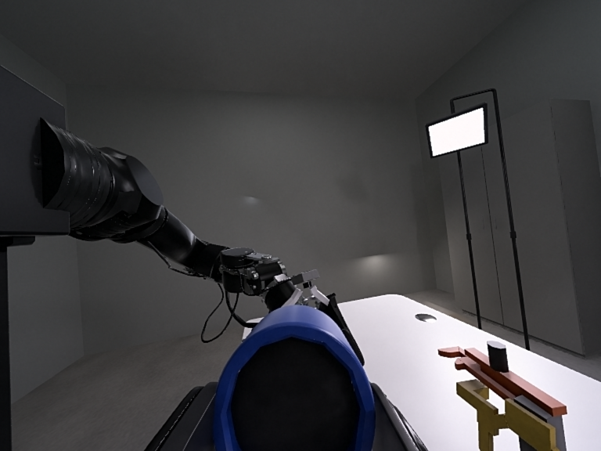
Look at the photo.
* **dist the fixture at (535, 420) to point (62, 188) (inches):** 17.2
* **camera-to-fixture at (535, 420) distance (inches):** 6.6
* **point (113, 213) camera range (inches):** 8.1
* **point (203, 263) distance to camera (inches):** 16.4
